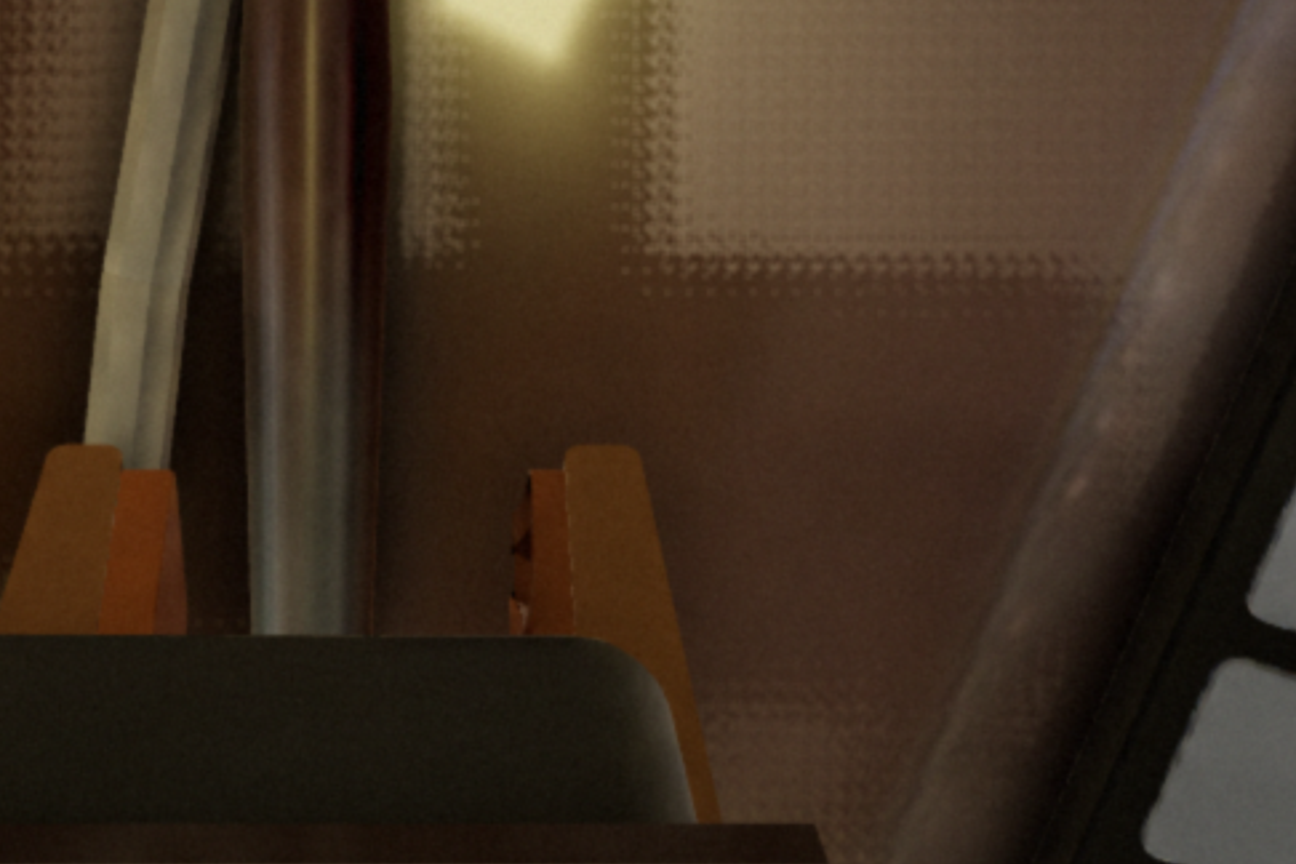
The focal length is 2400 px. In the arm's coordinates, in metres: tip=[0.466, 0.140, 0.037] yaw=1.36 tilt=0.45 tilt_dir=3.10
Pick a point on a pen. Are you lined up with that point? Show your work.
Pen: pixel (297, 260)
Where the gripper would land: (402, 389)
Offset right in the image ≈ -0.006 m
Offset up in the image ≈ 0.011 m
Image right, in the arm's axes = (cos(yaw), sin(yaw)) = (cos(1.36), sin(1.36)) = (0.209, 0.978)
Image up, in the arm's axes = (-sin(yaw), cos(yaw)) = (-0.978, 0.209)
Move = offset right · image right + offset up · image up = -0.006 · (0.209, 0.978) + 0.011 · (-0.978, 0.209) = (-0.012, -0.004) m
New position = tip + move = (0.466, 0.140) + (-0.012, -0.004) = (0.454, 0.136) m
Distance to move = √((-0.012)² + (-0.004)²) = 0.013 m
Lined up (within 0.02 m)? 0.013 < 0.02, so yes
